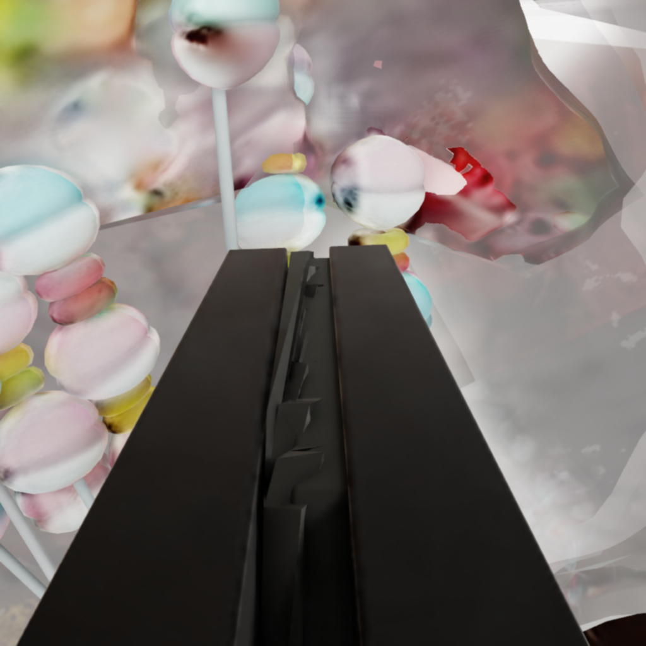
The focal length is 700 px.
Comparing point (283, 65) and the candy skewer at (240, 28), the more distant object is point (283, 65).
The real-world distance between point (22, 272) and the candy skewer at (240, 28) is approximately 7.9 centimeters.
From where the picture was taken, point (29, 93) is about 17.6 centimeters away.
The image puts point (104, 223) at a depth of 20.1 centimeters.
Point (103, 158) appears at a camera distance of 18.8 centimeters.
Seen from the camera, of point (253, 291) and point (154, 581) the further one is point (253, 291).
